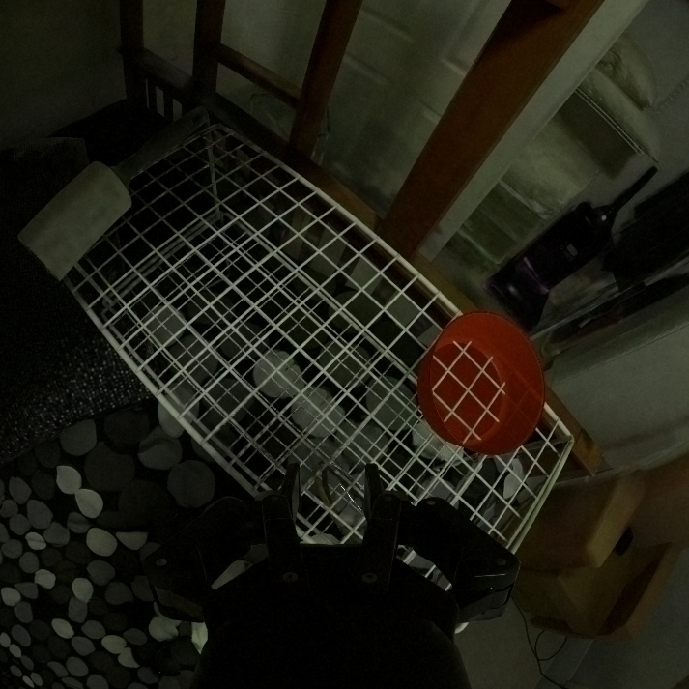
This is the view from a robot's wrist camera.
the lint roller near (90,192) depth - 26.0 centimeters
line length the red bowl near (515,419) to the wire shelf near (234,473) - 24.8 centimeters
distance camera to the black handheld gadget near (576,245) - 159.6 centimeters
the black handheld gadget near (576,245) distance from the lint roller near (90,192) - 194.5 centimeters
